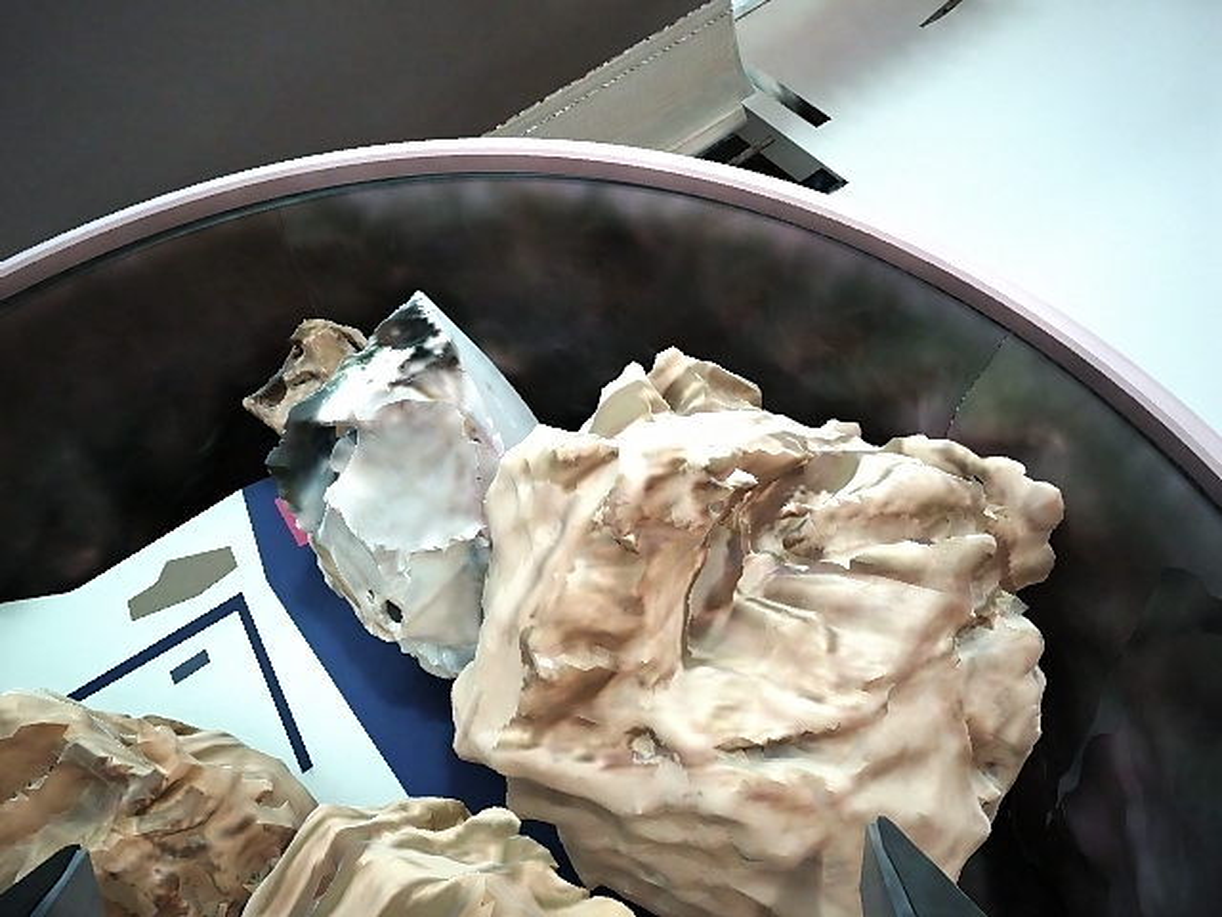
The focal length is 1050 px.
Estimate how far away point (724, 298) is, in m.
0.162
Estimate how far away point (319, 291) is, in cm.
18.3
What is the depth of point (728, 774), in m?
0.121
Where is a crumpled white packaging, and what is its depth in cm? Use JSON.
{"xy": [398, 447], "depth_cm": 14.2}
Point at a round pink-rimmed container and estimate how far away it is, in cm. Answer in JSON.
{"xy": [1016, 304], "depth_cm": 13.8}
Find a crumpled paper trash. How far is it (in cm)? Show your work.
Position in the image: (736, 684)
Opposite edges: (487, 571), (1030, 753)
Apparent size = √((1030 - 487)² + (753 - 571)²) = 573 px
Real size ≈ 7.2 cm
Depth = focal length · real size / apparent size = 1050 · 7.2 / 573 = 13.2 cm
